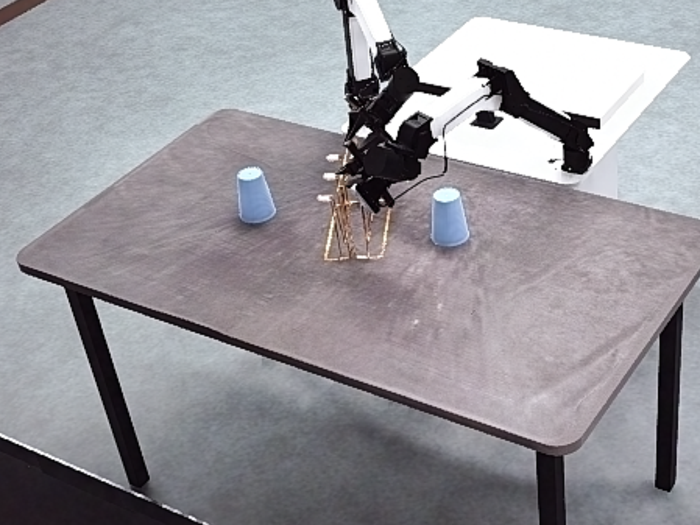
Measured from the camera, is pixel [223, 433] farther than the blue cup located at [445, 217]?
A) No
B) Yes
B
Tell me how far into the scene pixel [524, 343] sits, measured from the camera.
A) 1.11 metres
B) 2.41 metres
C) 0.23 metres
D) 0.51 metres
B
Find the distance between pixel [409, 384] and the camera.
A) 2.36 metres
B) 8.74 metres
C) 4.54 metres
A
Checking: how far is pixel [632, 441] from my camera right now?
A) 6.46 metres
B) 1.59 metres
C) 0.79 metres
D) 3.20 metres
D
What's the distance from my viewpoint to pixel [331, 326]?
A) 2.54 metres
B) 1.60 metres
A
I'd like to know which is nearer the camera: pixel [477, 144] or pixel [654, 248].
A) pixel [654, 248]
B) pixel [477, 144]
A
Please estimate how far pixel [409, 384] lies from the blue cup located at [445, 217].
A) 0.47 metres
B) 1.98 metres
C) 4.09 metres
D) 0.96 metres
A
